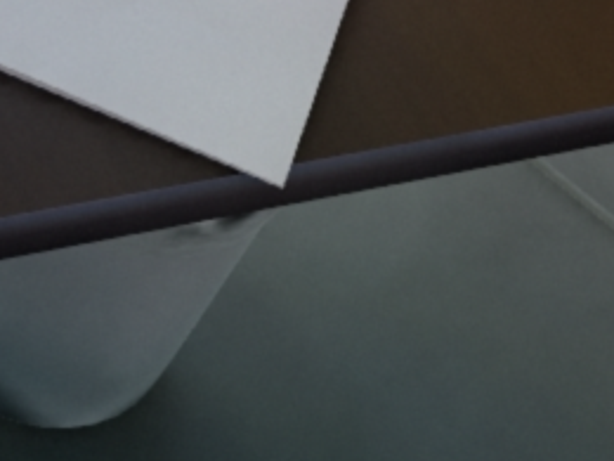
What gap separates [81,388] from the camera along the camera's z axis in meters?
2.15

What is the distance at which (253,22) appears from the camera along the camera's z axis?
139.8 cm

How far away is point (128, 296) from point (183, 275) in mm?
39

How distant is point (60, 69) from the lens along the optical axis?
4.392 feet

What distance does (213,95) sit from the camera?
1.36 m

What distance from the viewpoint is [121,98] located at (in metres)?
1.34

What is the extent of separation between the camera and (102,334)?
6.870ft

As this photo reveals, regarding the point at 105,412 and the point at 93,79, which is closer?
the point at 93,79

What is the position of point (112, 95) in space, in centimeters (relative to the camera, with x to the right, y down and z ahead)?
(-8.5, -5.9, 134.0)

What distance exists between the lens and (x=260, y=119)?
53.58 inches

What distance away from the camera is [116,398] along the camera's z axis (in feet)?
7.16

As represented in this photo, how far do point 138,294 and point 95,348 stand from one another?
0.07 meters

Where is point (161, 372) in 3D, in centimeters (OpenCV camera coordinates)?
(-10.5, 10.2, 221.8)

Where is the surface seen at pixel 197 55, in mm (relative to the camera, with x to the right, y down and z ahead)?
(-49, -78, 1373)

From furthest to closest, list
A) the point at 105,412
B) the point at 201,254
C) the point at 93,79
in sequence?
the point at 105,412 > the point at 201,254 > the point at 93,79

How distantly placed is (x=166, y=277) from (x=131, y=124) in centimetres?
72.0

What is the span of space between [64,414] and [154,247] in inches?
8.70

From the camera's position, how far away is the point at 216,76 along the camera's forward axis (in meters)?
1.37

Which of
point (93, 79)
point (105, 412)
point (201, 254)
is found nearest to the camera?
point (93, 79)

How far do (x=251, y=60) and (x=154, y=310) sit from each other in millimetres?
720

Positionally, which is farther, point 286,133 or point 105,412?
point 105,412

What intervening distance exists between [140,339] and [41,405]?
0.328 ft

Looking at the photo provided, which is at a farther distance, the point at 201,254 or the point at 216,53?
the point at 201,254
